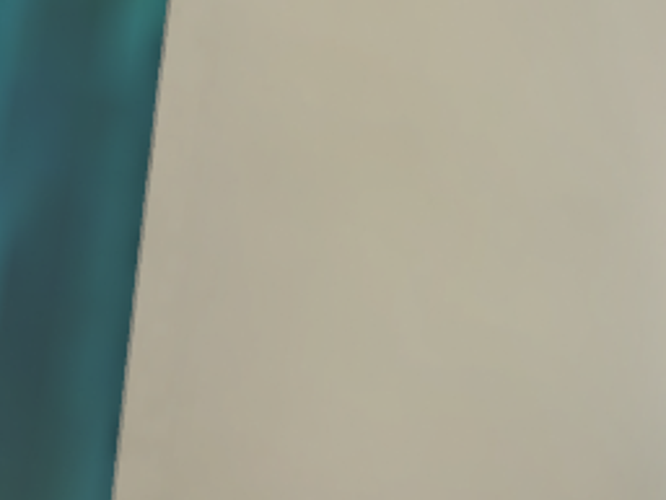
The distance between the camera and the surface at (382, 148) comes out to 27.0 cm.
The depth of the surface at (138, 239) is 26.3 cm.
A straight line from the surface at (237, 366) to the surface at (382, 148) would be 3.7 cm long.
